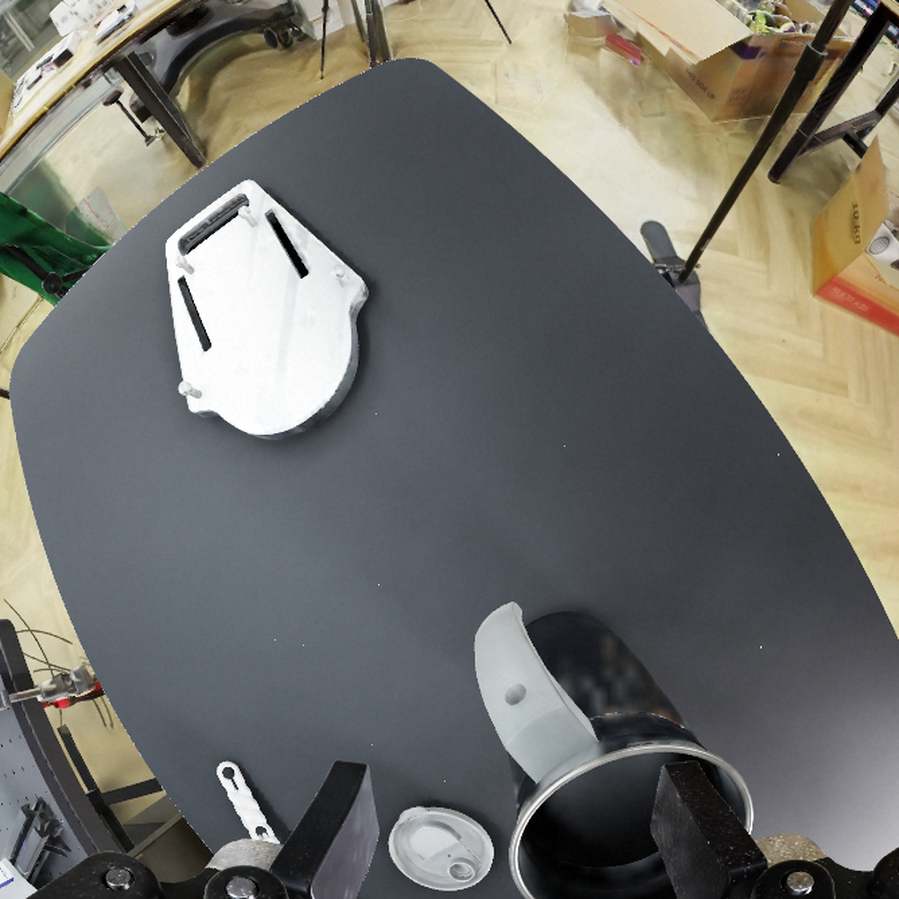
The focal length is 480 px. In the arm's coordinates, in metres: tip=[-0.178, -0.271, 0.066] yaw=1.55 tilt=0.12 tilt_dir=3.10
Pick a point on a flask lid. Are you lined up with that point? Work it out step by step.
Flask lid: at (443, 847)
Where the gripper would land: (515, 706)
Gap right in the image ≈ -0.057 m
Gap up in the image ≈ -0.210 m
Image right, in the arm's axes = (cos(yaw), sin(yaw)) = (cos(1.55), sin(1.55)) = (0.021, 1.000)
Image up, in the arm's axes = (-sin(yaw), cos(yaw)) = (-1.000, 0.021)
Move = gap right · image right + gap up · image up = -0.057 · (0.021, 1.000) + (-0.210) · (-1.000, 0.021) = (0.209, -0.061) m
Goal = tip + move = (-0.178, -0.271) + (0.209, -0.061) = (0.031, -0.332) m
Distance to move = √(0.209² + (-0.061)²) = 0.218 m
Lined up (within 0.02 m)? 0.218 ≥ 0.02, so no
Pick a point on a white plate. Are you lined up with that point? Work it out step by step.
White plate: at (236, 279)
Where the gripper would land: (515, 706)
Gap right in the image ≈ -0.251 m
Gap up in the image ≈ 0.277 m
Image right, in the arm's axes = (cos(yaw), sin(yaw)) = (cos(1.55), sin(1.55)) = (0.021, 1.000)
Image up, in the arm's axes = (-sin(yaw), cos(yaw)) = (-1.000, 0.021)
Move = gap right · image right + gap up · image up = -0.251 · (0.021, 1.000) + 0.277 · (-1.000, 0.021) = (-0.282, -0.245) m
Goal = tip + move = (-0.178, -0.271) + (-0.282, -0.245) = (-0.460, -0.516) m
Distance to move = √((-0.282)² + (-0.245)²) = 0.374 m
Lined up (within 0.02 m)? 0.374 ≥ 0.02, so no
